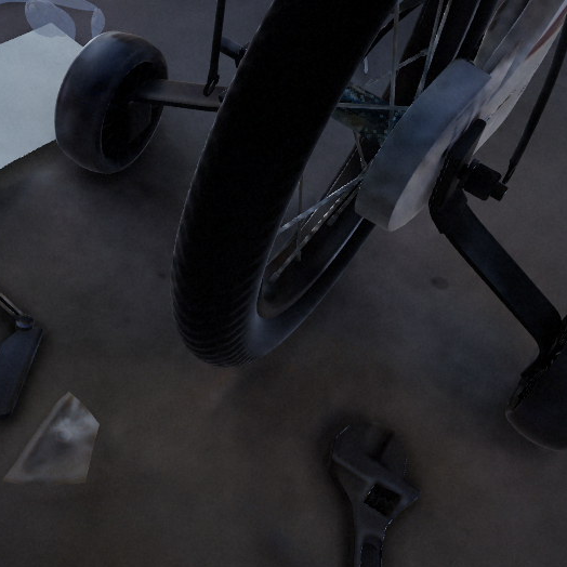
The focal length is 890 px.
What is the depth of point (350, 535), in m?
0.542
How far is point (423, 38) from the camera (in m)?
0.599
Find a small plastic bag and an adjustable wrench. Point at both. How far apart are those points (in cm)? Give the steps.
Small plastic bag: pixel (70, 445), depth ≈ 54.2 cm
Adjustable wrench: pixel (380, 472), depth ≈ 56.3 cm
Offset across the image ≈ 19.5 cm
Depth offset = 56.3 − 54.2 = 2.1 cm
Total distance = √(offset across the image² + depth offset²) = √(19.5² + 2.1²) = 19.6 cm
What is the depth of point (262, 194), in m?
0.383
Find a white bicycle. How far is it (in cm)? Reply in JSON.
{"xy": [400, 129], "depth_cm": 46.5}
